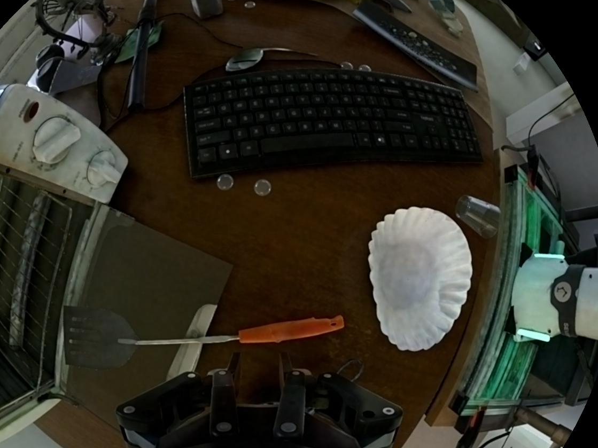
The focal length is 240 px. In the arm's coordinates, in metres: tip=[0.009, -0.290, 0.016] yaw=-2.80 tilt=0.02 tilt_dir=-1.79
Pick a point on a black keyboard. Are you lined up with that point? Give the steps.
Black keyboard: at (250, 129)
Going straight down, the gripper lands at: (261, 333)
Error right in the picture ≈ -0.013 m
Error up in the picture ≈ 0.231 m
Picture right, in the arm's axes = (cos(yaw), sin(yaw)) = (cos(-2.80), sin(-2.80)) = (-0.942, -0.335)
Picture up, in the arm's axes = (-sin(yaw), cos(yaw)) = (0.335, -0.942)
Move = error right · picture right + error up · picture up = -0.013 · (-0.942, -0.335) + 0.231 · (0.335, -0.942) = (0.090, -0.213) m
Goal = tip + move = (0.009, -0.290) + (0.090, -0.213) = (0.099, -0.503) m
Distance to move = √(0.090² + (-0.213)²) = 0.231 m
Lined up (within 0.02 m)? 0.231 ≥ 0.02, so no
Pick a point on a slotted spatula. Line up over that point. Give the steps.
Slotted spatula: at (108, 323)
Going straight down, the gripper lands at: (261, 333)
Error right in the picture ≈ -0.168 m
Error up in the picture ≈ 0.014 m
Picture right, in the arm's axes = (cos(yaw), sin(yaw)) = (cos(-2.80), sin(-2.80)) = (-0.942, -0.335)
Picture up, in the arm's axes = (-sin(yaw), cos(yaw)) = (0.335, -0.942)
Move = error right · picture right + error up · picture up = -0.168 · (-0.942, -0.335) + 0.014 · (0.335, -0.942) = (0.163, 0.043) m
Goal = tip + move = (0.009, -0.290) + (0.163, 0.043) = (0.172, -0.247) m
Distance to move = √(0.163² + 0.043²) = 0.169 m
Lined up already (within 0.02 m)? 0.169 ≥ 0.02, so no
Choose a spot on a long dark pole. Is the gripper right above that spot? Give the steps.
Long dark pole: at (137, 100)
Going straight down, the gripper lands at: (261, 333)
Error right in the picture ≈ -0.141 m
Error up in the picture ≈ 0.264 m
Picture right, in the arm's axes = (cos(yaw), sin(yaw)) = (cos(-2.80), sin(-2.80)) = (-0.942, -0.335)
Picture up, in the arm's axes = (-sin(yaw), cos(yaw)) = (0.335, -0.942)
Move = error right · picture right + error up · picture up = -0.141 · (-0.942, -0.335) + 0.264 · (0.335, -0.942) = (0.221, -0.201) m
Goal = tip + move = (0.009, -0.290) + (0.221, -0.201) = (0.230, -0.491) m
Distance to move = √(0.221² + (-0.201)²) = 0.299 m
Lined up (within 0.02 m)? 0.299 ≥ 0.02, so no
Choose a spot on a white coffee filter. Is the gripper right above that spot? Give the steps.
White coffee filter: at (415, 304)
Going straight down, the gripper lands at: (261, 333)
Error right in the picture ≈ 0.193 m
Error up in the picture ≈ 0.028 m
Picture right, in the arm's axes = (cos(yaw), sin(yaw)) = (cos(-2.80), sin(-2.80)) = (-0.942, -0.335)
Picture up, in the arm's axes = (-sin(yaw), cos(yaw)) = (0.335, -0.942)
Move = error right · picture right + error up · picture up = 0.193 · (-0.942, -0.335) + 0.028 · (0.335, -0.942) = (-0.172, -0.091) m
Goal = tip + move = (0.009, -0.290) + (-0.172, -0.091) = (-0.163, -0.381) m
Distance to move = √((-0.172)² + (-0.091)²) = 0.195 m
Lined up (within 0.02 m)? 0.195 ≥ 0.02, so no
